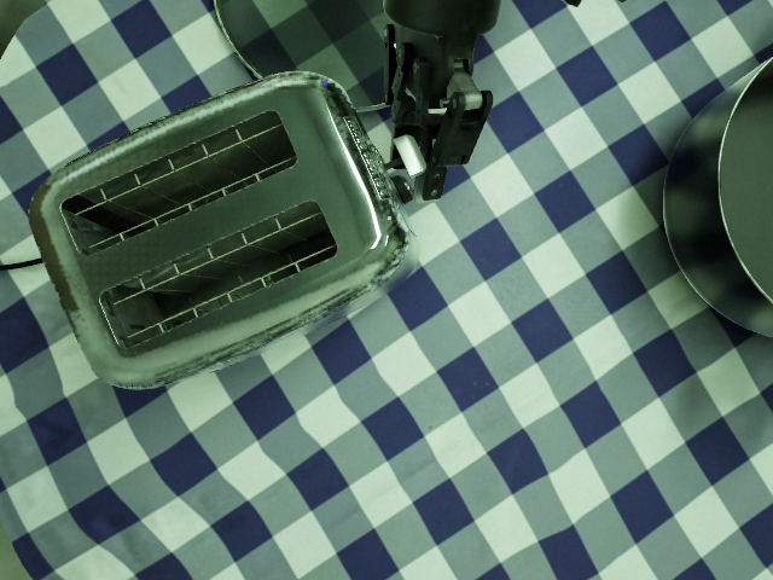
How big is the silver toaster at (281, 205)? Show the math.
Actual size ~ 23.6 cm
Opposite edges: (59, 300), (417, 147)
Size in pixels = sqrt((417 - 59)**2 + (300 - 147)**2) = 389 px
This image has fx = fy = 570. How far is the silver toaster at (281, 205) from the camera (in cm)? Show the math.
Distance from the camera = focal length * actual size / size in pixels = 570 * 23.6 / 389 = 34.6 cm
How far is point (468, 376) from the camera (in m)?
0.509
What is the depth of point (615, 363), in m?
0.510
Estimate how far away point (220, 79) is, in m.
0.519
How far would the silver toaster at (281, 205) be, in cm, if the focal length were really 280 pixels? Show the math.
Distance from the camera = focal length * actual size / size in pixels = 280 * 23.6 / 389 = 17.0 cm
